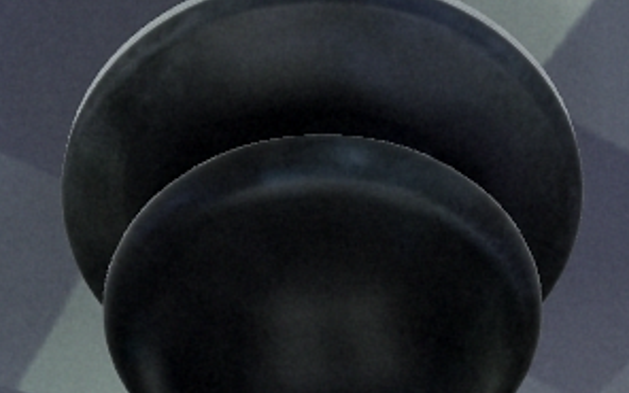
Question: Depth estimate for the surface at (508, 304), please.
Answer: 5.4 inches

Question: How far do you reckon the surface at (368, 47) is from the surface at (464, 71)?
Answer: 0.4 inches

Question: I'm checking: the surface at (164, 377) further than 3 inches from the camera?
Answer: yes

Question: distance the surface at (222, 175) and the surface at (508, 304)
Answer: 1.2 inches

